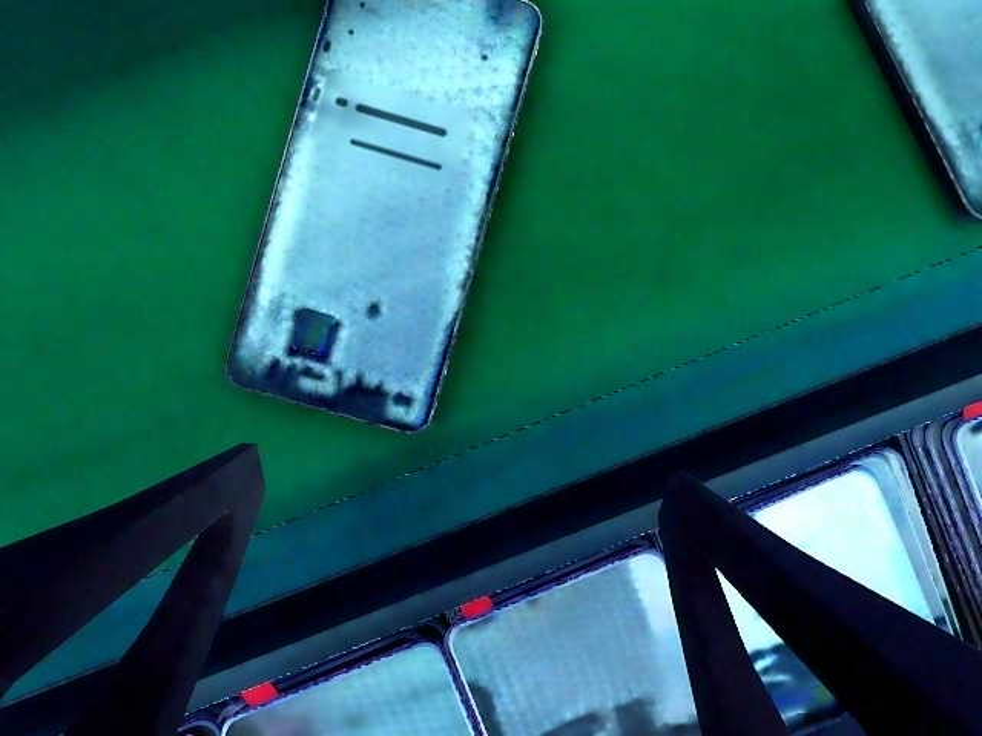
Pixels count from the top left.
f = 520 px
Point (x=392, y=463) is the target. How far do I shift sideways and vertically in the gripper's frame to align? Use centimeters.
3.2 cm left, 5.1 cm down
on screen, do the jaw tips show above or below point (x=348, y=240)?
Below
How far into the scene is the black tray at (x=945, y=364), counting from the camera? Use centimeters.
17.8 cm
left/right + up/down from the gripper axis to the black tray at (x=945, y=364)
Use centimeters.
16.2 cm right, 1.0 cm down
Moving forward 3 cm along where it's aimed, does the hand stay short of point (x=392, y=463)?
Yep
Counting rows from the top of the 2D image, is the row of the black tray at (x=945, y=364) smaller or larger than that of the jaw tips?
Smaller
